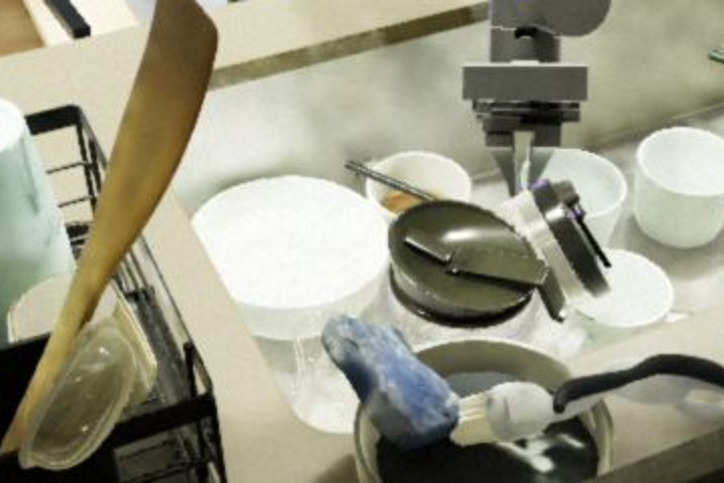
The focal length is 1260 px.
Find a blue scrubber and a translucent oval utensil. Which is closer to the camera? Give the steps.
Blue scrubber: pixel (433, 415), depth ~ 61.9 cm
Translucent oval utensil: pixel (69, 409), depth ~ 49.0 cm
Compare the depths: 49.0 < 61.9
Answer: translucent oval utensil
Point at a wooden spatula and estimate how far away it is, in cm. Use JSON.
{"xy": [127, 210], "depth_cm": 51.1}
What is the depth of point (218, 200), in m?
1.051
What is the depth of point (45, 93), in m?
0.973
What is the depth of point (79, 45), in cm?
102.8
